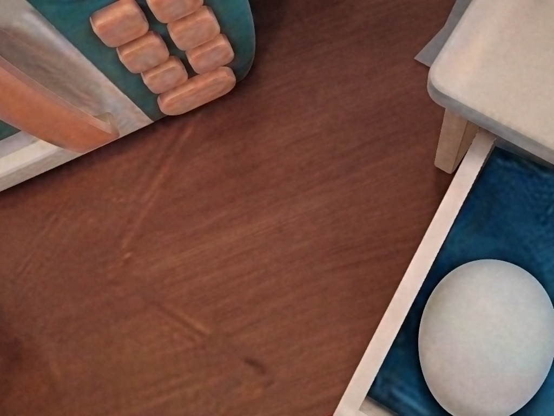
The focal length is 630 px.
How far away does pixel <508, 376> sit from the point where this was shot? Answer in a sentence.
I'd say 18.9 cm.
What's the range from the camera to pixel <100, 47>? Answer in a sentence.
It's roughly 23.0 cm from the lens.
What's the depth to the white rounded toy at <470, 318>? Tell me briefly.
19.2 cm or so.
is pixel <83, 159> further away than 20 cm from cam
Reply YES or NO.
YES
